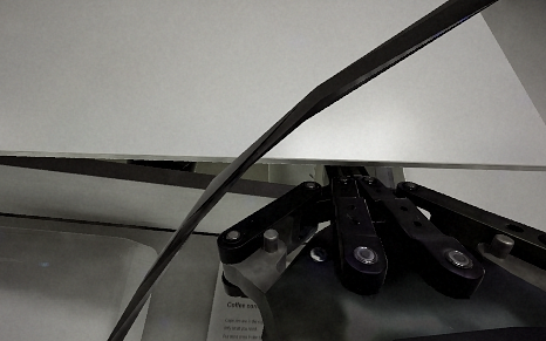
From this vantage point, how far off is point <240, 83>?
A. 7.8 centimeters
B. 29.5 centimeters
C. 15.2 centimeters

C

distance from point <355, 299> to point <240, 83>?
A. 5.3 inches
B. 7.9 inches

A

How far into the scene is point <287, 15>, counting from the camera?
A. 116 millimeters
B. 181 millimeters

B

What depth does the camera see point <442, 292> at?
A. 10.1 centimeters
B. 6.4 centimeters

B

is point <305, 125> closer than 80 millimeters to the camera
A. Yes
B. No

B

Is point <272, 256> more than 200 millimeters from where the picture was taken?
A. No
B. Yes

A

